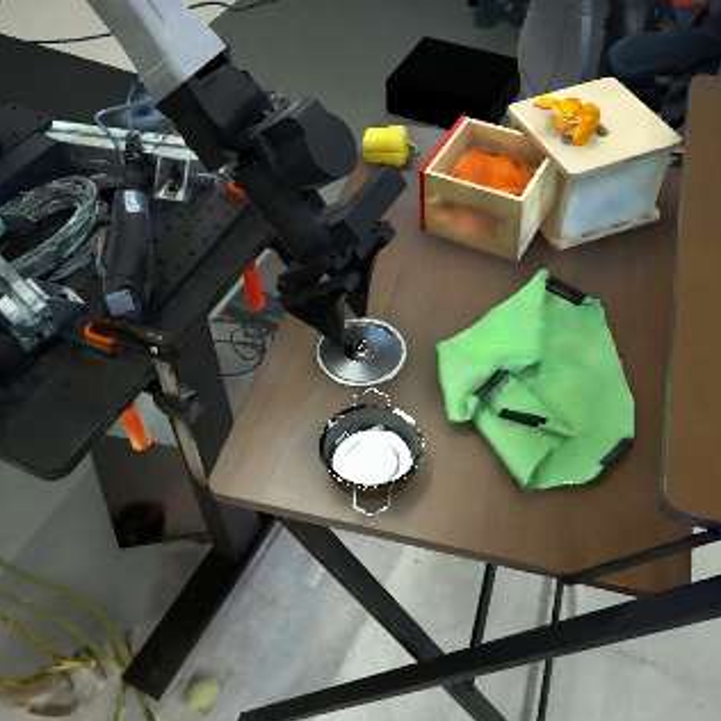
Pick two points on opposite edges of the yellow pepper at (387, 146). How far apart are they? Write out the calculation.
Real size: about 7.4 cm
Opposite edges: (362, 146), (419, 146)
Apparent size = 419 - 362 = 57 px
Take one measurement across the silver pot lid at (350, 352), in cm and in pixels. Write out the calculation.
Real size: about 9.7 cm
Opposite edges: (315, 352), (406, 352)
Apparent size = 406 - 315 = 91 px
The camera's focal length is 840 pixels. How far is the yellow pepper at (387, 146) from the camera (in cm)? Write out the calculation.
Depth = focal length * real size / apparent size = 840 * 7.4 / 57 = 109.1 cm
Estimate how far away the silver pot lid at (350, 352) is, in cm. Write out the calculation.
Depth = focal length * real size / apparent size = 840 * 9.7 / 91 = 89.5 cm
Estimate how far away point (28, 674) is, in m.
1.411
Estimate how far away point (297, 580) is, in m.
1.517
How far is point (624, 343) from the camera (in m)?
0.914
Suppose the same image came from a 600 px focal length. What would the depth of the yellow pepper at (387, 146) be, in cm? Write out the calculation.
Depth = focal length * real size / apparent size = 600 * 7.4 / 57 = 77.9 cm
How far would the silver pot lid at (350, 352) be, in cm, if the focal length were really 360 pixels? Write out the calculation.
Depth = focal length * real size / apparent size = 360 * 9.7 / 91 = 38.4 cm
